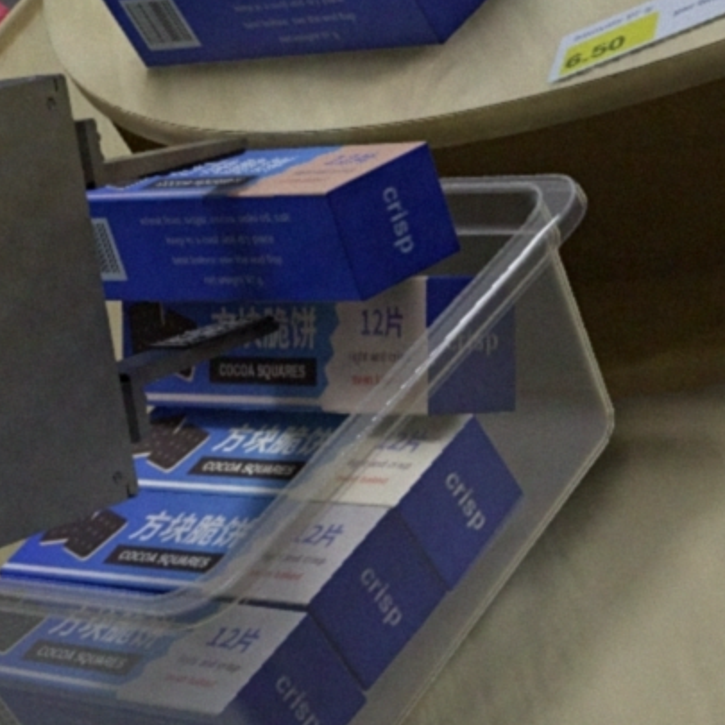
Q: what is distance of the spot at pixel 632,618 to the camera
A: 1.23 metres
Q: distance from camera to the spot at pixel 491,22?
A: 1.35 metres
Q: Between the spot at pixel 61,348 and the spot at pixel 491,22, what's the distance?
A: 0.24 metres
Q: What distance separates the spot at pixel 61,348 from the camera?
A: 1.24 metres
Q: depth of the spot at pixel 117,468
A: 1.26 metres
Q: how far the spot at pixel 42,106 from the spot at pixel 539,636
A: 0.27 metres
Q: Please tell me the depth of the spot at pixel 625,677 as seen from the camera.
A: 1.20 metres
